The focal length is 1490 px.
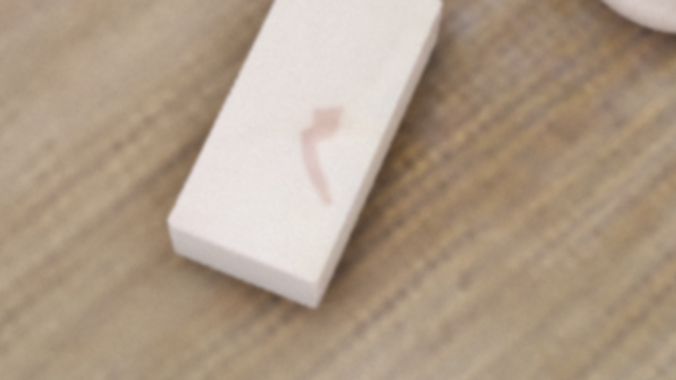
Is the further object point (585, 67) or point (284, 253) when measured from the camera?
point (585, 67)

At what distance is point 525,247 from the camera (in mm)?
276

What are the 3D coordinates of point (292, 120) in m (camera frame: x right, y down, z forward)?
(-0.008, -0.012, 0.267)

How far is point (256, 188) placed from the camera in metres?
0.262

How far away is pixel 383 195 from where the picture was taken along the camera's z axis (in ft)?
0.917

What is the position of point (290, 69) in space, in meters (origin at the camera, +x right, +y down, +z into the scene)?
(-0.009, -0.022, 0.271)

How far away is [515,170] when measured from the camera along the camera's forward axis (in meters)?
0.282

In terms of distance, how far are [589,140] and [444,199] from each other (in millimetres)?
30

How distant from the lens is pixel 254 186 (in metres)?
0.262

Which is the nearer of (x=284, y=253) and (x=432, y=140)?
(x=284, y=253)

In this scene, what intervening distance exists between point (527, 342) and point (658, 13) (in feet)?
0.229

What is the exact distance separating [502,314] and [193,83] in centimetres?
7.4

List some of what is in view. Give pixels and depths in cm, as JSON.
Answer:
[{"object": "flat wooden block", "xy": [266, 219], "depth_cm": 26.0}]

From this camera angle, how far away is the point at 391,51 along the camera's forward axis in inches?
10.75

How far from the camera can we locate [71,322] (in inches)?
10.57

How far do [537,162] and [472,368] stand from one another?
4.3 centimetres

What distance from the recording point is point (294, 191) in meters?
0.262
